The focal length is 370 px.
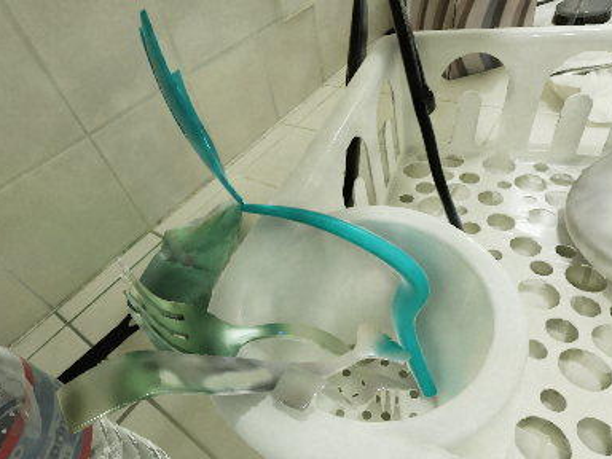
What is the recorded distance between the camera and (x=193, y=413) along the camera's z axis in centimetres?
24.1

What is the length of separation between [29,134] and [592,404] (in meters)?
0.395

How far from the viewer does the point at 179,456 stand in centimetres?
22.4

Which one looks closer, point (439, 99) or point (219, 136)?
point (219, 136)

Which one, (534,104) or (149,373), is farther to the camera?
(534,104)

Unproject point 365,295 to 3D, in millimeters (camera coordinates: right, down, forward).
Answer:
(35, 39, 219)

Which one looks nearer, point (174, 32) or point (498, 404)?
point (498, 404)

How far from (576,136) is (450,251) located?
230mm

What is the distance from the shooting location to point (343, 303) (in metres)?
0.221

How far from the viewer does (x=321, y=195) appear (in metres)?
0.212

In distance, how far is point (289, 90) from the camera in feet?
1.610

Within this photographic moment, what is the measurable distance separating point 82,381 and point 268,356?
85 millimetres

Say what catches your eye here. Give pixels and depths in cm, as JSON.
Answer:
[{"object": "black long-handled utensil", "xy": [411, 70], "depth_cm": 28.2}, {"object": "teal fork utensil", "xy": [416, 297], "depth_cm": 17.8}, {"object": "metal utensil", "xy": [182, 373], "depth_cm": 9.9}, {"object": "silver cutlery", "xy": [204, 338], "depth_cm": 13.4}]

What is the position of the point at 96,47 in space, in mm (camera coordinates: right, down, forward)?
(-164, -143, 287)

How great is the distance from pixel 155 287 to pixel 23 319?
12.6cm

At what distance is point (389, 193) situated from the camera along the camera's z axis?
33.5cm

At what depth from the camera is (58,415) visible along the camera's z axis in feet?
0.429

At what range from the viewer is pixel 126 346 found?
0.286 metres
